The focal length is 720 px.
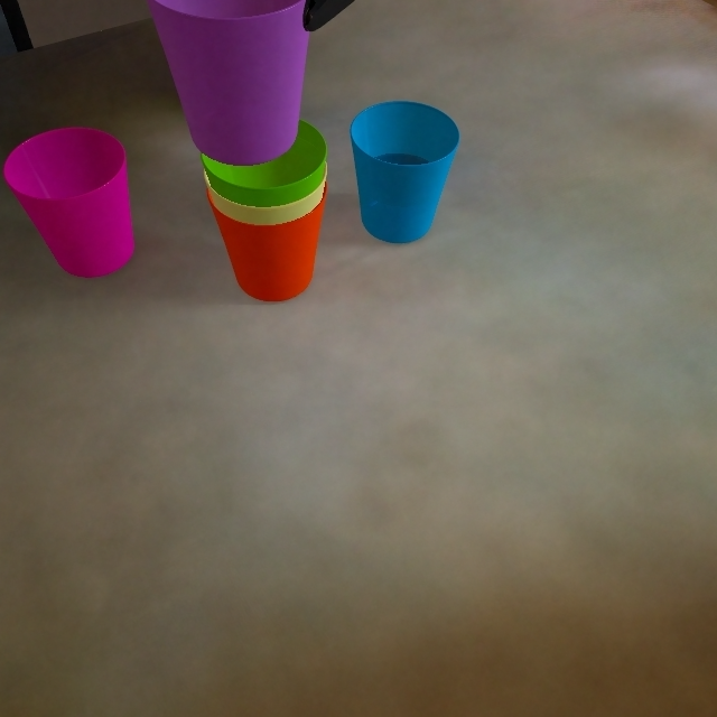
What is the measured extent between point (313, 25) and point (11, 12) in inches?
25.82

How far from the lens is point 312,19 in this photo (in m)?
0.317

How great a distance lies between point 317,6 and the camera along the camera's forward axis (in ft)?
1.031

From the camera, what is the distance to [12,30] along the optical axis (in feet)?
2.694

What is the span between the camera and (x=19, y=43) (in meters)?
0.834

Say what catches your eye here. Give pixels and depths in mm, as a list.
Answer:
- pink plastic cup (70,161): 522 mm
- blue plastic cup (389,155): 566 mm
- yellow plastic cup (304,208): 451 mm
- orange plastic cup (268,266): 483 mm

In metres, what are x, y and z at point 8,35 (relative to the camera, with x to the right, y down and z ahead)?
(-0.399, -0.368, 0.819)

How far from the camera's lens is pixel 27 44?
2.756 ft

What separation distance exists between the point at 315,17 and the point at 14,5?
656mm

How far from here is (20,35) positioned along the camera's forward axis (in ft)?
2.721

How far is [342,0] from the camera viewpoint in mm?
321

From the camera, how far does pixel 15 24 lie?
2.683ft

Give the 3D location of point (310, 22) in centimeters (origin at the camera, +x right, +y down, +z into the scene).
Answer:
(-2.1, -14.9, 31.9)
